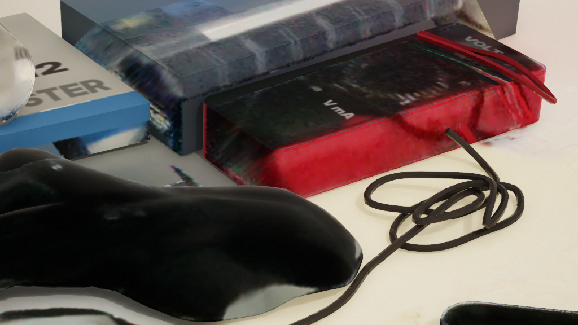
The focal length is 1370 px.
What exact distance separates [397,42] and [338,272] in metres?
0.212

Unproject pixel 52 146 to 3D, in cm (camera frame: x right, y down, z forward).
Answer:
(-11.9, -0.8, 68.7)

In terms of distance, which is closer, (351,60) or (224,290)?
(224,290)

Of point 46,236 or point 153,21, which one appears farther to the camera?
point 153,21

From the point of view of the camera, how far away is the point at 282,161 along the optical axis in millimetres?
653

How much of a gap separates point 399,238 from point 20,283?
17.3 cm

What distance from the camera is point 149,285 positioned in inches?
22.57

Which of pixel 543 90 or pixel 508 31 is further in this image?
pixel 508 31

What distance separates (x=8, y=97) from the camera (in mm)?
671

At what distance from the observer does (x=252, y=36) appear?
732 millimetres

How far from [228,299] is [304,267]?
0.119ft

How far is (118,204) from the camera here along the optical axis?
0.604 meters

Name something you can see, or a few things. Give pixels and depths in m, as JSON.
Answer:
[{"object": "black cable", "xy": [470, 189], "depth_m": 0.665}, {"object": "red black box", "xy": [438, 92], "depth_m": 0.712}]

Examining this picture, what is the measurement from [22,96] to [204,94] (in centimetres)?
9.2

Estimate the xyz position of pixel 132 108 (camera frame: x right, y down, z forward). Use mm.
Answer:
(-80, -28, 702)

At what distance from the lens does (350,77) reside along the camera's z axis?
2.375 feet

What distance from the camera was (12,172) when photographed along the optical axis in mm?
621

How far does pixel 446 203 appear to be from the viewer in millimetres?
650
